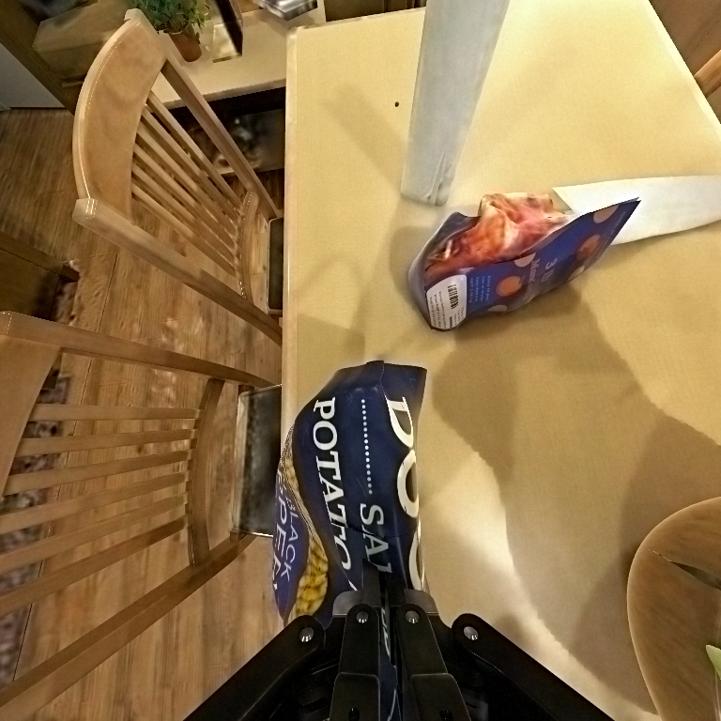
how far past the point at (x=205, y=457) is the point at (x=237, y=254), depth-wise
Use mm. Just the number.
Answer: 108
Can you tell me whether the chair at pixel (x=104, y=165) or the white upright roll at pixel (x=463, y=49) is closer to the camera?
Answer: white upright roll
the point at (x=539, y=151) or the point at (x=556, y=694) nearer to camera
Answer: point at (x=556, y=694)
